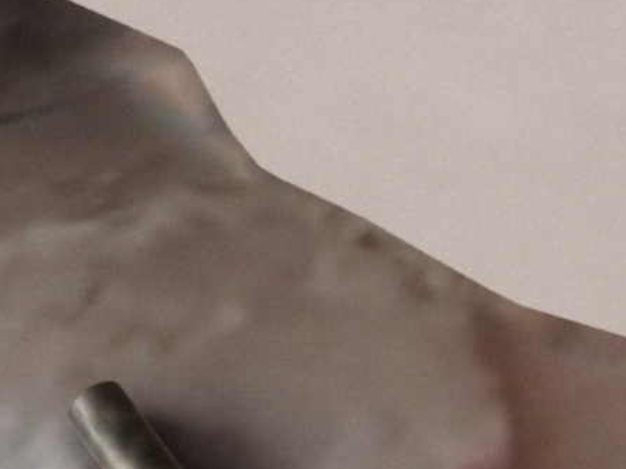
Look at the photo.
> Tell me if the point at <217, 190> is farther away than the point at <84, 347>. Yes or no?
Yes
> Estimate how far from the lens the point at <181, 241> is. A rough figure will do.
23 cm
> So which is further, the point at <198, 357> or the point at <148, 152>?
The point at <148, 152>
